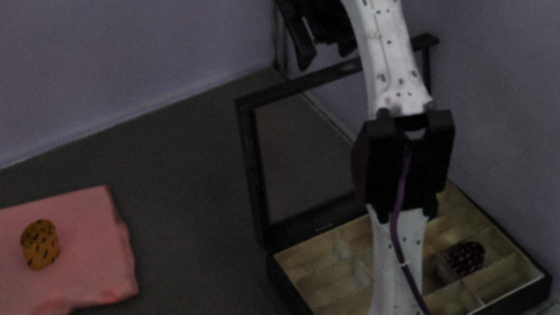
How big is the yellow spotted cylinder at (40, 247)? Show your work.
True size ≈ 7.1 cm
Edges: (32, 221), (47, 266)
Size in pixels = √((47 − 32)² + (266 − 221)²) = 47 px
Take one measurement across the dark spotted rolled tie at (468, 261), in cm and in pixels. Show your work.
True size ≈ 4.7 cm
Edges: (459, 243), (474, 272)
Size in pixels = √((474 − 459)² + (272 − 243)²) = 33 px
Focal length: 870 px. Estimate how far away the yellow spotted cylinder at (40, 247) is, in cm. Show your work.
Distance from the camera = focal length × true size ÷ size in pixels = 870 × 7.1 ÷ 47 = 131.4 cm
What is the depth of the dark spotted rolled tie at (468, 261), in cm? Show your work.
Distance from the camera = focal length × true size ÷ size in pixels = 870 × 4.7 ÷ 33 = 123.9 cm
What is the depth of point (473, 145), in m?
1.325
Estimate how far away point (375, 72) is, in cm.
90.5
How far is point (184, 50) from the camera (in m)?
1.656
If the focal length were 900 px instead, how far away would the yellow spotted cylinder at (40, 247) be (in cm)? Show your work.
Distance from the camera = focal length × true size ÷ size in pixels = 900 × 7.1 ÷ 47 = 136.0 cm
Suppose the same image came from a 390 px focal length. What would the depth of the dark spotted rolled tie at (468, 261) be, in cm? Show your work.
Distance from the camera = focal length × true size ÷ size in pixels = 390 × 4.7 ÷ 33 = 55.5 cm
